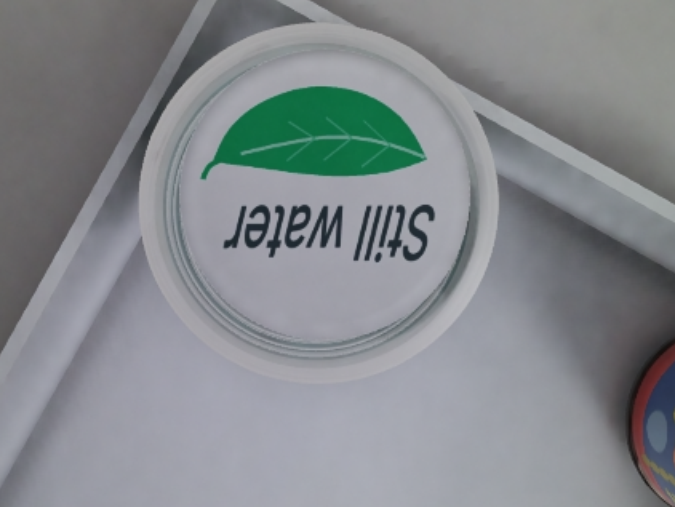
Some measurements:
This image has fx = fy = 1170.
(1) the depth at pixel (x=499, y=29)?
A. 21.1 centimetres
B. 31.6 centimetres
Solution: B.
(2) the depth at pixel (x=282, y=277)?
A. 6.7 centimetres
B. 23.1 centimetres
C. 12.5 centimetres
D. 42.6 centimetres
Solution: C.
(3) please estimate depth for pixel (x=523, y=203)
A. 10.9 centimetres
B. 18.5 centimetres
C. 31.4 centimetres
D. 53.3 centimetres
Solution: C.
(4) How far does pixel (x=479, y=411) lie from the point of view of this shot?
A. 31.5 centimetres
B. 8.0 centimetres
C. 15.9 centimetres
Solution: A.
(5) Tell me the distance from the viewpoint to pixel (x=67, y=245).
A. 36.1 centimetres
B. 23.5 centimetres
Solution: B.
